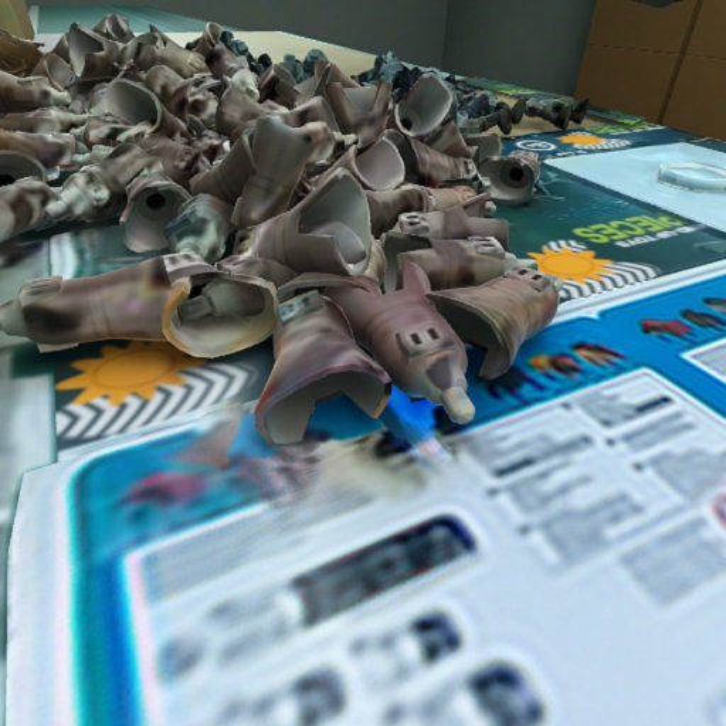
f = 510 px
Quick one: depth of the spot at pixel (301,645)? Measure in mm. Use a full sentence.
=> The estimated depth of the spot at pixel (301,645) from the camera is 78 millimetres.
camera distance: the hollow toy component near (324,355) less than the spot at pixel (288,712)?
=> no
The spot at pixel (699,243) — depth? Measure in mm. Use a full sentence.
=> The spot at pixel (699,243) appears at a camera distance of 205 millimetres.
From the spot at pixel (20,227), how far is the hollow toy component near (324,355)? Measure in mm. Use a full sentence.
=> The spot at pixel (20,227) and the hollow toy component near (324,355) sit about 151 millimetres from each other.
Could you figure out which of the spot at pixel (155,600) and the spot at pixel (20,227) is farther away? Use a full sentence.
=> Ranking the spot at pixel (155,600) and the spot at pixel (20,227) by depth, the farther comes out as the spot at pixel (20,227).
i need the depth for the spot at pixel (400,698)
Measure in mm. Use a full sentence.
=> The spot at pixel (400,698) lies at roughly 73 millimetres from the camera.
Say the depth of the spot at pixel (109,587). Measure in mm. Use a full sentence.
=> The camera is separated from the spot at pixel (109,587) by 85 millimetres.
Estimate, in the real 3D scene, the distance from the spot at pixel (109,587) to the spot at pixel (699,243). Measure in mm. Use a full sentence.
=> As the crow flies, the spot at pixel (109,587) to the spot at pixel (699,243) is 232 millimetres.
